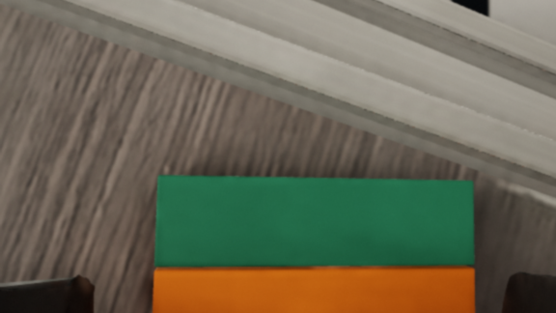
in-plane offset from the gripper's centerline to the spot at x=514, y=245 (mm): right by 57, then up by 2
in-plane offset from the gripper's centerline to the spot at x=201, y=168 (mm): left by 25, then up by 24
the spot at x=514, y=245 distance from viewpoint (mm): 158
the spot at x=118, y=277 left or right of hand: left
fingertip plane to the spot at x=201, y=168 (mm): 28
